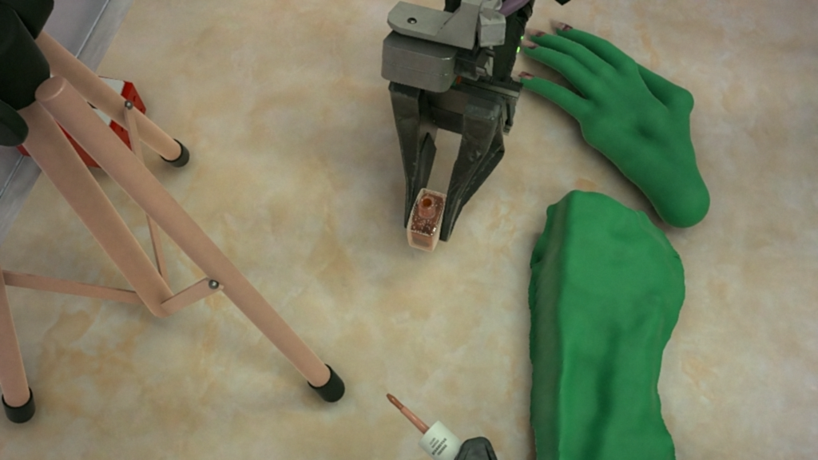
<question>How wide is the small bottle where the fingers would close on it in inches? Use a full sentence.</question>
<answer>The real width of the small bottle is roughly 0.8 inches.</answer>
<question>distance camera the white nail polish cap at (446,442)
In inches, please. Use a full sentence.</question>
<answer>The distance from the camera to the white nail polish cap at (446,442) comes out to 15.0 inches.</answer>
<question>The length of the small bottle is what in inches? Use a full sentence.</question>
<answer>In real life, the small bottle is about 1.7 inches long.</answer>
